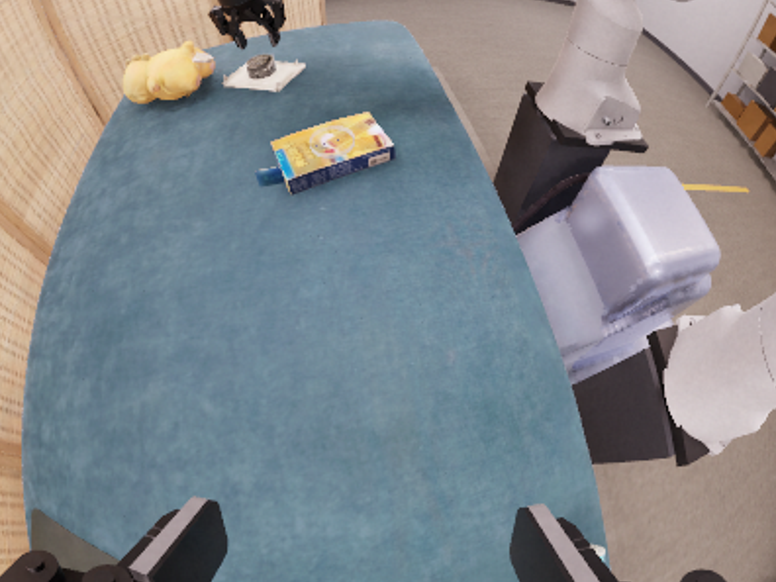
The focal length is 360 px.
Please report the distance between the fingertips and the point at (249, 351). [cm] A rough figure will do. Just the number.
29
How deep is the yellow snack box located at (291, 151) relative to the fingertips, in the gripper's pointing direction (cm)? A rough figure will do. Just the number.
35
Camera view: the yellow snack box located at (291, 151) left or right of the gripper?
left
Side offset from my fingertips to the point at (479, 289) (cm)? A rough figure will do. Just the number. Count left as positive.
-11
How deep is the point at (318, 518) relative to the fingertips, in the gripper's pointing direction (cm)? A rough figure will do. Just the number.
18
